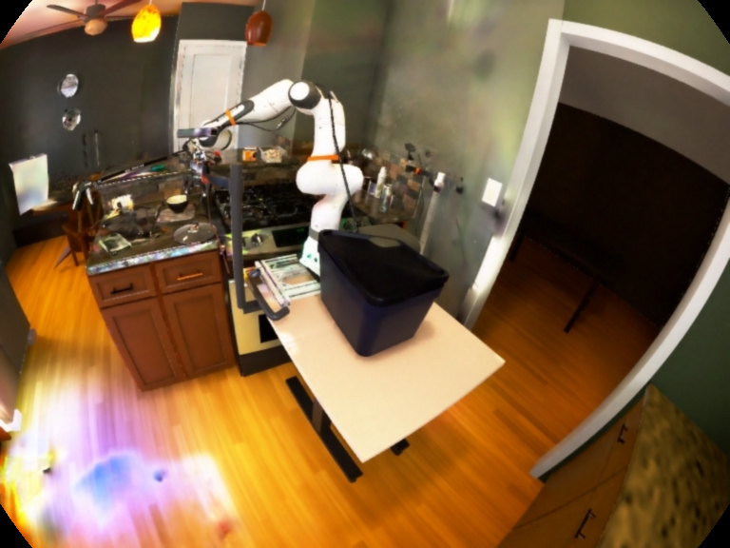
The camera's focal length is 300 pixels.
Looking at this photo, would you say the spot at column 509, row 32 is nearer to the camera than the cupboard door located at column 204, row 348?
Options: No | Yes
Yes
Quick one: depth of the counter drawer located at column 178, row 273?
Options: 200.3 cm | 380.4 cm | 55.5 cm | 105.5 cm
105.5 cm
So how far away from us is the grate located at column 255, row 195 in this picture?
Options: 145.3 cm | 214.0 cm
145.3 cm
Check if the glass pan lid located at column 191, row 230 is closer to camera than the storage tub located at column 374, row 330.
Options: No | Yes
No
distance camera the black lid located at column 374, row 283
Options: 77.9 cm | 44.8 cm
77.9 cm
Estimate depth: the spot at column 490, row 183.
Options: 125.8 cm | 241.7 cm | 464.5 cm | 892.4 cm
125.8 cm
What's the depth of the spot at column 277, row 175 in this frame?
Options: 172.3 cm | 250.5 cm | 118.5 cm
172.3 cm
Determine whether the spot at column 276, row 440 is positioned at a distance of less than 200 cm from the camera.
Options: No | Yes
Yes
